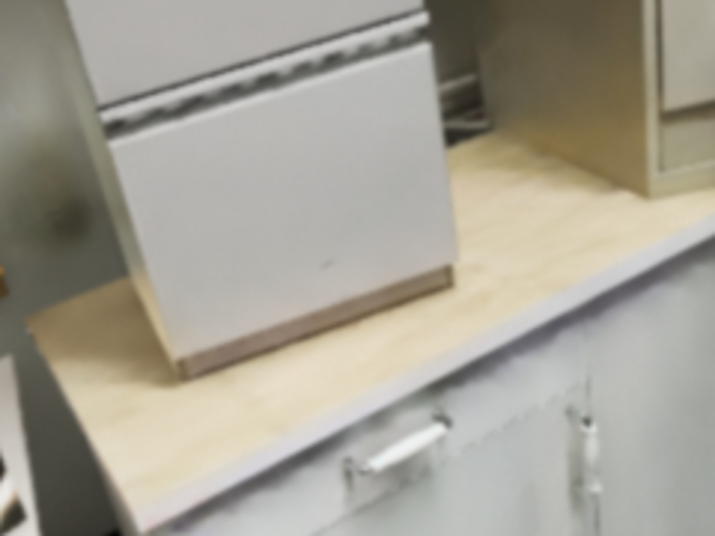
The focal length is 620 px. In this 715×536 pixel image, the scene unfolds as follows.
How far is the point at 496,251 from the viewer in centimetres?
97.3

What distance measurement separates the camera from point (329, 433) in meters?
0.668

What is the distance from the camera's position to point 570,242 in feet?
3.160

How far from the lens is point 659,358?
1027 millimetres

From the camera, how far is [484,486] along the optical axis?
0.870 metres

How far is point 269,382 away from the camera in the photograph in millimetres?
722

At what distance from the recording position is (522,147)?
144.8 centimetres

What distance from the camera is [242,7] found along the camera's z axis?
0.637 metres

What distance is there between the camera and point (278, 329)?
30.71 inches

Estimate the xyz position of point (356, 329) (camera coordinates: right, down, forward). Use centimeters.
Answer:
(-1.5, 7.7, 81.6)

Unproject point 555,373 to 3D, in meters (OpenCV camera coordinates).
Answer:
(0.224, 0.133, 0.898)

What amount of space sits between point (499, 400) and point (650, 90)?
476mm

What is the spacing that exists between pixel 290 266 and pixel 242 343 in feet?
0.380

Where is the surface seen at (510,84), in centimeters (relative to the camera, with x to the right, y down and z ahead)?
(28.6, -38.7, 146.9)

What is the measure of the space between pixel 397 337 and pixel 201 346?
0.764 feet

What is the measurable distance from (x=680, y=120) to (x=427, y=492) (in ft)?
2.016
